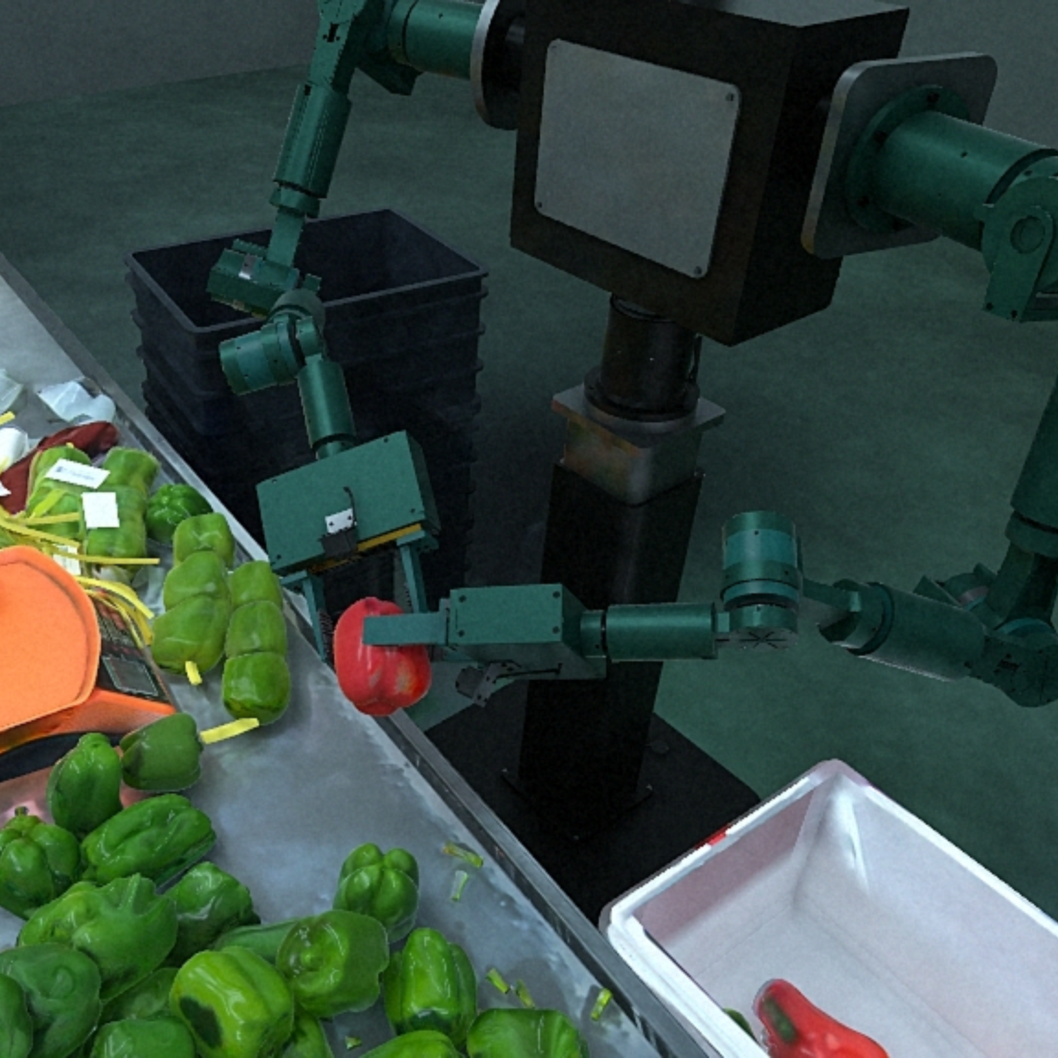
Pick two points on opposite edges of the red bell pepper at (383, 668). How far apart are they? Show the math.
Physical span ≈ 9.5 cm
Opposite edges: (352, 606), (402, 707)
Span in pixels = √((402 − 352)² + (707 − 606)²) = 113 px
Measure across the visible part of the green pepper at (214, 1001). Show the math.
Physical span ≈ 9.7 cm
Opposite edges: (168, 1001), (293, 1001)
Span in pixels = 293 − 168 = 125 px
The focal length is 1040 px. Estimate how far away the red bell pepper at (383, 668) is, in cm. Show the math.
Distance = focal length × physical span / span in pixels = 1040 × 9.5 / 113 = 87.4 cm
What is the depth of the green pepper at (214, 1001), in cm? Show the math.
Distance = focal length × physical span / span in pixels = 1040 × 9.7 / 125 = 80.7 cm
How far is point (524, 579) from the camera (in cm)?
264.7
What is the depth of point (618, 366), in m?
1.164
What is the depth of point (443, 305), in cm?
193.7
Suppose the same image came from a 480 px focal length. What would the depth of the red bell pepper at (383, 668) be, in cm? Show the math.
Distance = focal length × physical span / span in pixels = 480 × 9.5 / 113 = 40.4 cm
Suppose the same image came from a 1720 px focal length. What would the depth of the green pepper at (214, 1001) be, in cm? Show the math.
Distance = focal length × physical span / span in pixels = 1720 × 9.7 / 125 = 133.5 cm
